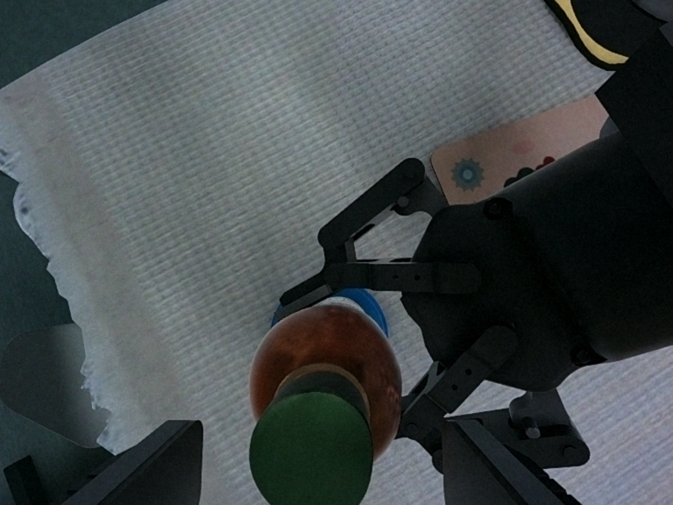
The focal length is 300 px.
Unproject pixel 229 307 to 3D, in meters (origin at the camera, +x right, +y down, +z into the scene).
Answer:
(-0.100, 0.051, 0.279)

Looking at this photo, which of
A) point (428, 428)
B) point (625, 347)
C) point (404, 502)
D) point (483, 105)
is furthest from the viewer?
point (483, 105)

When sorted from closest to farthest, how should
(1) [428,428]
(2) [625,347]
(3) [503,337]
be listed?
1. (2) [625,347]
2. (3) [503,337]
3. (1) [428,428]

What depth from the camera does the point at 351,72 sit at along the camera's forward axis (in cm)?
30.9

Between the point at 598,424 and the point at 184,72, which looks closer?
the point at 598,424

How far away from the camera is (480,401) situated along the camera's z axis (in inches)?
10.48

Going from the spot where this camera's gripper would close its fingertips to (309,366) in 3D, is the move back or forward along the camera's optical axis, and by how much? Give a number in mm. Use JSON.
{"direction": "forward", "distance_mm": 27}

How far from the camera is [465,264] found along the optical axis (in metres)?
0.115

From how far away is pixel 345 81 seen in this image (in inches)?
12.12

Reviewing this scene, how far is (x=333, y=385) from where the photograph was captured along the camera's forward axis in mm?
78

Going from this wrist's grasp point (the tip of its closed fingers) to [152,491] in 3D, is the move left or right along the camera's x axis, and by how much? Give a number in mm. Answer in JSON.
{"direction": "left", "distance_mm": 29}

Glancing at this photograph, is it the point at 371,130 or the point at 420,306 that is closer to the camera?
the point at 420,306

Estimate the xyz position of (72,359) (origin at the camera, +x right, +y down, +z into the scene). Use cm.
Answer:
(-46.4, 18.9, 52.6)

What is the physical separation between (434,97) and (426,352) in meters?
0.251

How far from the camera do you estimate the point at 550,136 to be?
29.4 centimetres

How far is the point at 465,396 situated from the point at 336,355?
0.061 metres

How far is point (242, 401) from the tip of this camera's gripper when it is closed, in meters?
0.232

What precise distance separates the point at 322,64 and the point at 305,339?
1.000 feet

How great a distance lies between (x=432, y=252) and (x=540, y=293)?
0.138 feet

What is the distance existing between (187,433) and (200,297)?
23.7 centimetres

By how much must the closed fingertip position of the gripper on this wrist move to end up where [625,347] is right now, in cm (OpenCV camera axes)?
(9.2, -2.0, 2.5)

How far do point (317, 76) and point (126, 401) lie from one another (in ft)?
1.179

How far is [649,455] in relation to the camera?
258 mm

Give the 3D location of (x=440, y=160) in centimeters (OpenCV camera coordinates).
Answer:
(10.1, -9.0, 29.2)

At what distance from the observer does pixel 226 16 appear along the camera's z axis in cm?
31.8

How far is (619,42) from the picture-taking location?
16.4 centimetres

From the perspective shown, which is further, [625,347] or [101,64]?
[101,64]
